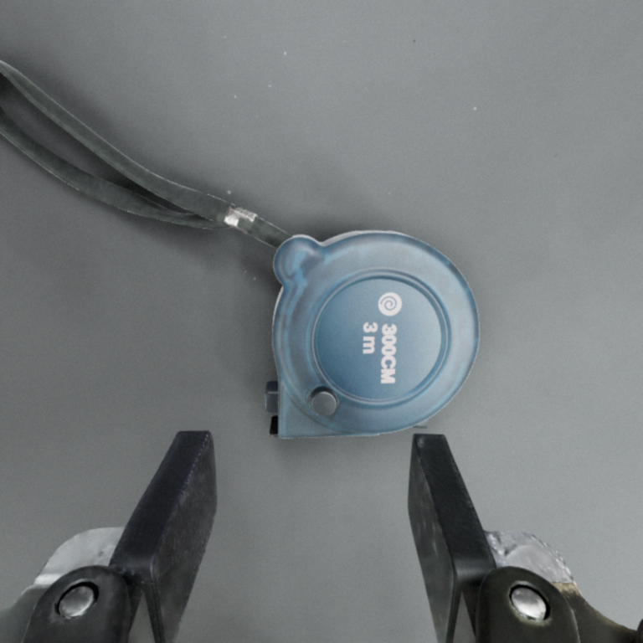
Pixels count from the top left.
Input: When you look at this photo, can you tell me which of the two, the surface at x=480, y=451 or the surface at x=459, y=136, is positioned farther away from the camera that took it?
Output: The surface at x=480, y=451.
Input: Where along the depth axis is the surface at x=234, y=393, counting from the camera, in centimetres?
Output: 16.1 cm.
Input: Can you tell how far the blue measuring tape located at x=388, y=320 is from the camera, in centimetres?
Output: 12.6 cm.
